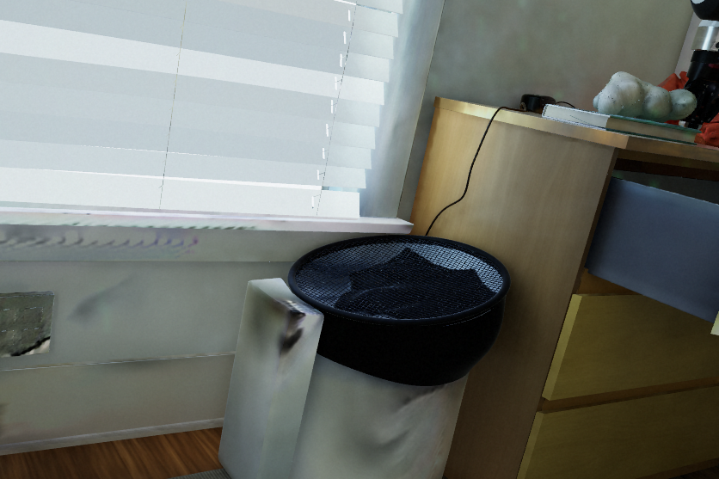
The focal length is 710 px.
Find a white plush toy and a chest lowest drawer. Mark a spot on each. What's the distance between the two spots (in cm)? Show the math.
White plush toy: at (625, 95), depth ≈ 127.6 cm
Chest lowest drawer: at (589, 436), depth ≈ 138.4 cm
Gap across the image ≈ 64.4 cm
Depth gap = 138.4 - 127.6 = 10.8 cm
Total distance = √(gap across the image² + depth gap²) = √(64.4² + 10.8²) = 65.3 cm
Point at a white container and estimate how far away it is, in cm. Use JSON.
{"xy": [261, 416], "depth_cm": 125.3}
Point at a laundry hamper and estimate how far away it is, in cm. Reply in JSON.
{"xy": [387, 470], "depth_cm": 126.0}
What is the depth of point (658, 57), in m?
1.902
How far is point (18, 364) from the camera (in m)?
1.278
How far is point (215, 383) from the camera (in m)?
1.497
